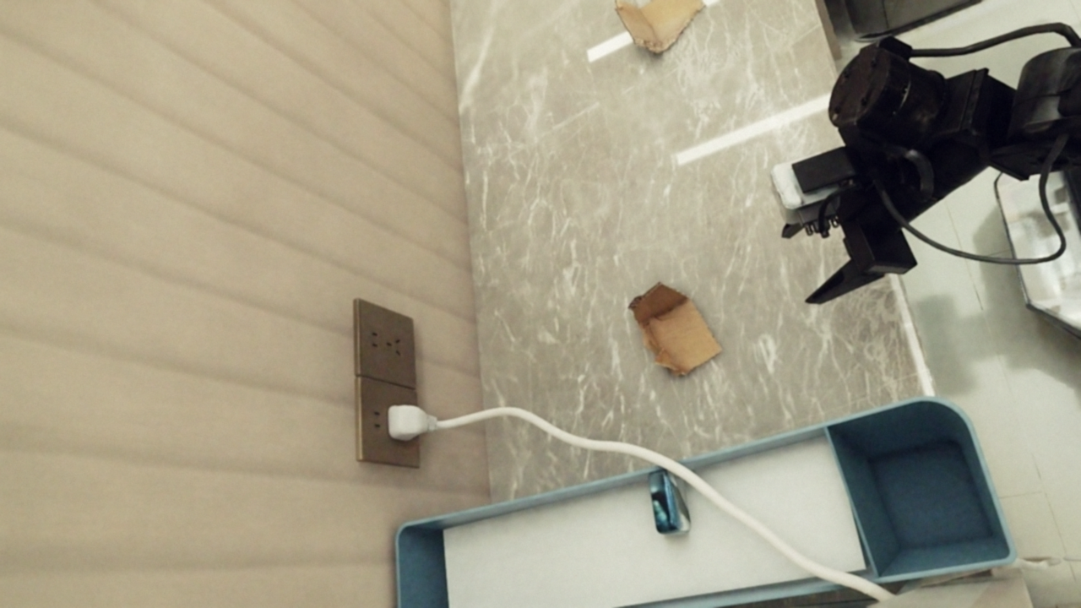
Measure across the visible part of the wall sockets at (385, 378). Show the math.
Physical size ≈ 17.2 cm
Opposite edges: (384, 307), (388, 465)
Apparent size = √((388 − 384)² + (465 − 307)²) = 158 px
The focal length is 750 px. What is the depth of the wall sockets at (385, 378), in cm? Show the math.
Depth = focal length × physical size ÷ apparent size = 750 × 17.2 ÷ 158 = 81.6 cm
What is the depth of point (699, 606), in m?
0.578
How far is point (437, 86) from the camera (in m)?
1.089
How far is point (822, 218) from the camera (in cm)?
52.7
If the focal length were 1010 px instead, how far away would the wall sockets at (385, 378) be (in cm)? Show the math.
Depth = focal length × physical size ÷ apparent size = 1010 × 17.2 ÷ 158 = 109.9 cm
